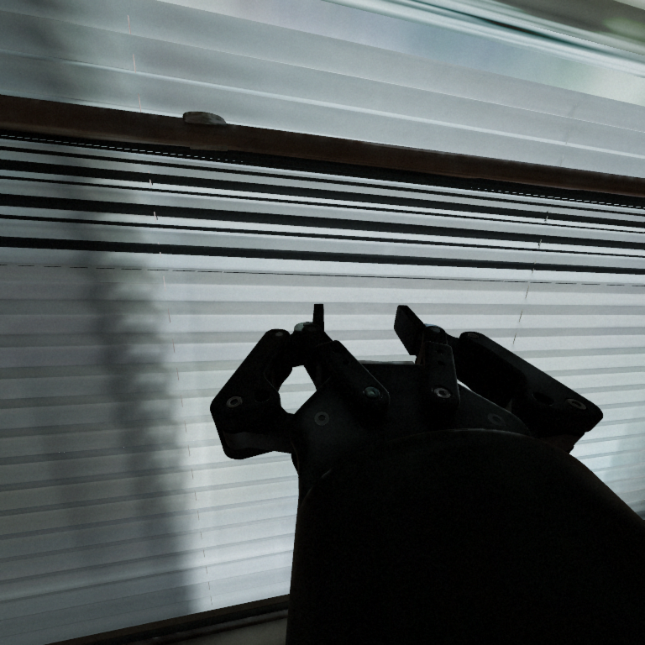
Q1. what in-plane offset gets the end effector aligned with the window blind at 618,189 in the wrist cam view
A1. Right: 333 millimeters, then up: 97 millimeters.

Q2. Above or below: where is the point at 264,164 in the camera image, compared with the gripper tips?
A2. Above.

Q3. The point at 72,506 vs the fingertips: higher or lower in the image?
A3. Lower.

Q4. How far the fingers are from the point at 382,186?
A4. Around 147 millimeters.

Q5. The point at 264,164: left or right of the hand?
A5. Left.

